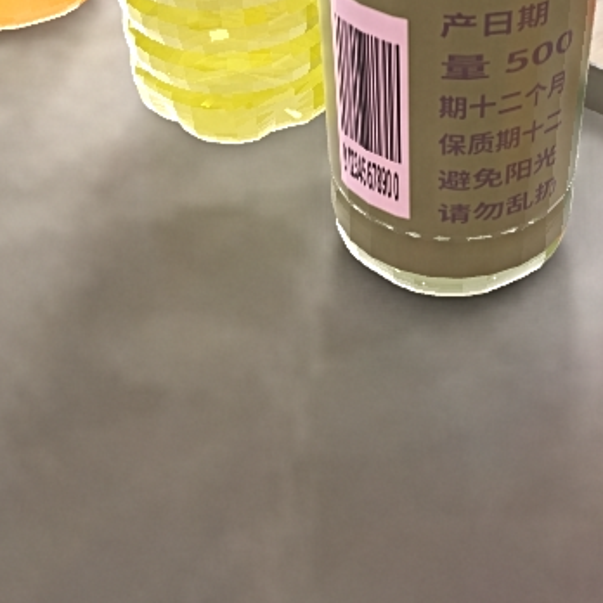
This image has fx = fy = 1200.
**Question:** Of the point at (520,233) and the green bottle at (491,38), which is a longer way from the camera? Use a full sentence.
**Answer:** Seen from the camera, of the point at (520,233) and the green bottle at (491,38) the further one is the point at (520,233).

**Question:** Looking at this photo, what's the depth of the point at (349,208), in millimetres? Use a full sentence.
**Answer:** The range from the camera to the point at (349,208) is 306 mm.

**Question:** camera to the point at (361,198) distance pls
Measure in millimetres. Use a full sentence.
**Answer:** Along the camera's viewing axis, the point at (361,198) is 297 mm out.

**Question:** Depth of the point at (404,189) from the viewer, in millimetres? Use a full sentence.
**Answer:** The distance between the lens and the point at (404,189) is 284 mm.

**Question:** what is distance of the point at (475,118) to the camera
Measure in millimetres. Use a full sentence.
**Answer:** The camera sees the point at (475,118) at a depth of 265 mm.

